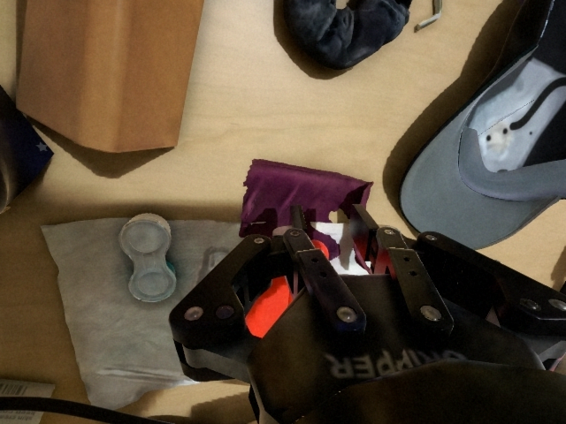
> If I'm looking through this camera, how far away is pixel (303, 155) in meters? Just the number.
0.192
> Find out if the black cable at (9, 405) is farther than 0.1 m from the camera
yes
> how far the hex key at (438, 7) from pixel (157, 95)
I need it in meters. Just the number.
0.207
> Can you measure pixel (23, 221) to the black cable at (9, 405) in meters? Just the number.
0.100
